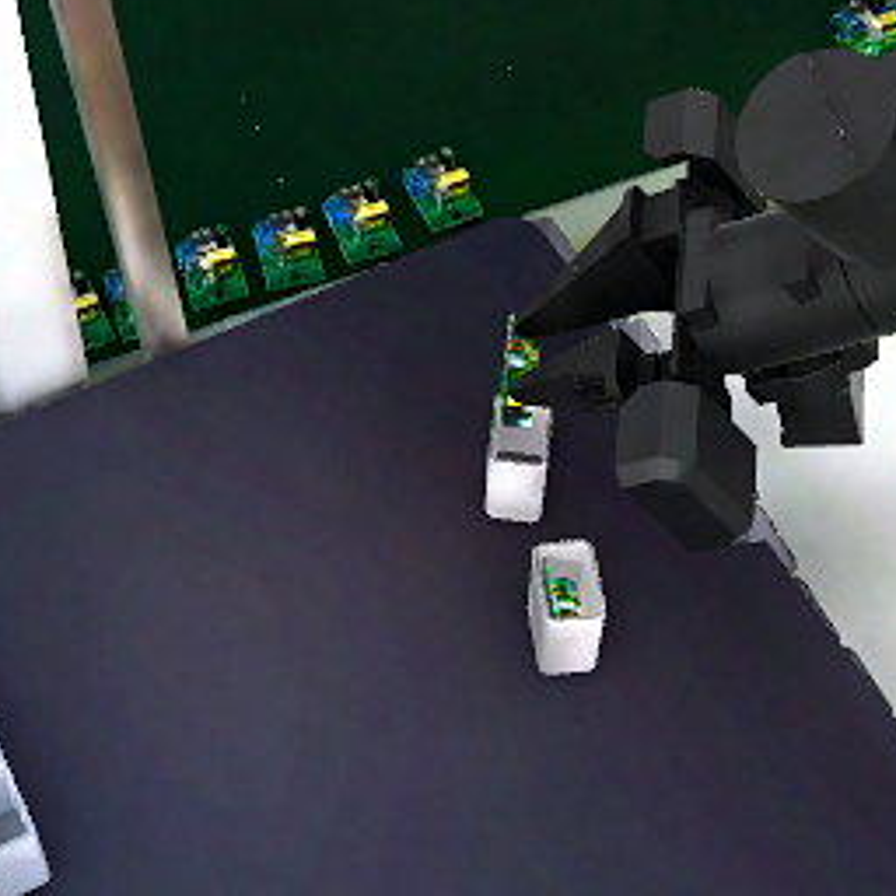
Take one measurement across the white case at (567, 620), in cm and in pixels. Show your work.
Real span ≈ 5.5 cm
Edges: (560, 543), (572, 671)
Apparent span = √((572 − 560)² + (671 − 543)²) = 129 px
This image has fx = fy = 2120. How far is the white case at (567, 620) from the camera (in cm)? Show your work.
Depth = focal length × real span ÷ apparent span = 2120 × 5.5 ÷ 129 = 90.4 cm
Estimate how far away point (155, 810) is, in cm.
87.1
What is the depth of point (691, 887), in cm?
83.7
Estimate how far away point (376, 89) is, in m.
1.20
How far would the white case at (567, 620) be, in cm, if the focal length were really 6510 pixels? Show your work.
Depth = focal length × real span ÷ apparent span = 6510 × 5.5 ÷ 129 = 277.6 cm
